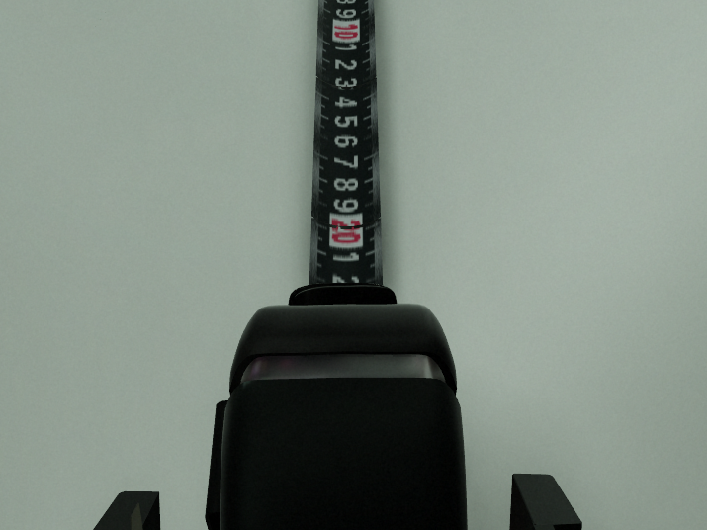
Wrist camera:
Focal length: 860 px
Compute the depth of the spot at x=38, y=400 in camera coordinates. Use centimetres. about 24 cm
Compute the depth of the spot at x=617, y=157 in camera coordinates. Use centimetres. about 30 cm
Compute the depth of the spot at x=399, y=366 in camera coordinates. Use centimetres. about 15 cm
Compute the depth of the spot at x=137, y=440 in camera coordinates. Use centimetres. about 24 cm
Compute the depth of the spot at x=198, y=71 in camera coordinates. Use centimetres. about 33 cm
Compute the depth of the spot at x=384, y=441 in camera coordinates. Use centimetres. about 14 cm
